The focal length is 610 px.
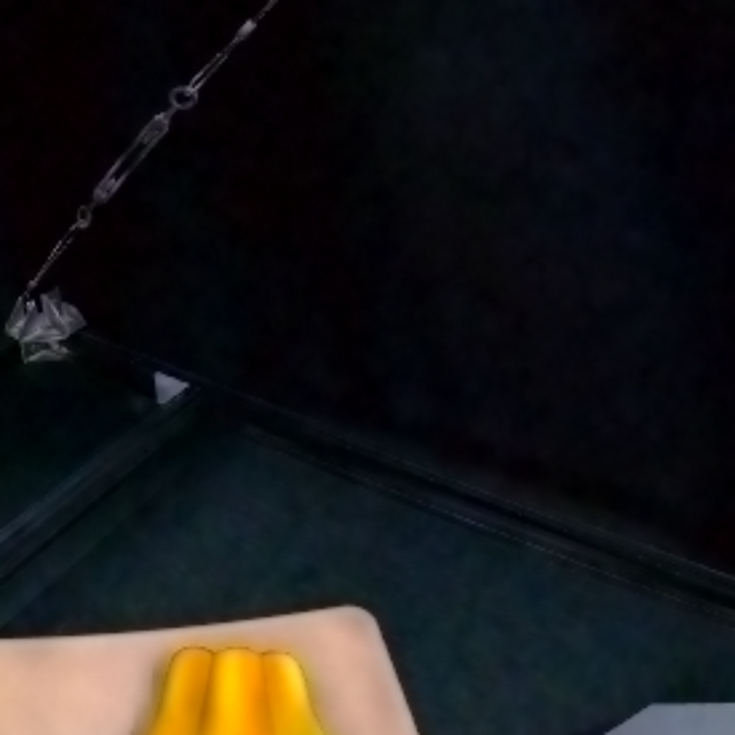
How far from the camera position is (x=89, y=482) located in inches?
11.93

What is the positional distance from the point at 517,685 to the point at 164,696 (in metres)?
0.196

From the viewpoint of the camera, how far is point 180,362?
16.56 inches

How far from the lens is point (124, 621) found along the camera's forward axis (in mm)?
253

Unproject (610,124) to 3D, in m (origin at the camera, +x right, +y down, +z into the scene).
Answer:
(0.109, -0.104, 0.240)

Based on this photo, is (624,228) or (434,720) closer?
(434,720)

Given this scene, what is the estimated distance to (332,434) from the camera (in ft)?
1.213

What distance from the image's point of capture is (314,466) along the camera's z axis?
370 millimetres

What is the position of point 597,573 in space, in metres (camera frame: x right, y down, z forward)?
(0.132, 0.112, 0.316)

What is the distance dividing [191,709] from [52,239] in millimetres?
404

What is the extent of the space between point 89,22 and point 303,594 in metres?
0.361

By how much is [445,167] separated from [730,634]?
0.297m

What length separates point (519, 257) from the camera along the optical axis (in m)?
0.285

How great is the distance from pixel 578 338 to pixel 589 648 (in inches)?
6.08

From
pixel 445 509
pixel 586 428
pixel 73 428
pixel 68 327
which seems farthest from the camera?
pixel 68 327

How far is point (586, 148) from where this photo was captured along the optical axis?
24.9cm

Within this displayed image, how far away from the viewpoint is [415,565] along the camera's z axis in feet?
1.025

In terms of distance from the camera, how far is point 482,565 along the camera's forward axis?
0.318 metres

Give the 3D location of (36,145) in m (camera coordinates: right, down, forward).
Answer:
(-0.229, -0.161, 0.368)

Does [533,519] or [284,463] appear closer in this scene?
[533,519]

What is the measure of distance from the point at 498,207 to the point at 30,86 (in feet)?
1.041

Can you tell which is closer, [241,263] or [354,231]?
[354,231]

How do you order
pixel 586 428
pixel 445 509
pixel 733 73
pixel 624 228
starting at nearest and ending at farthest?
pixel 733 73 → pixel 624 228 → pixel 586 428 → pixel 445 509
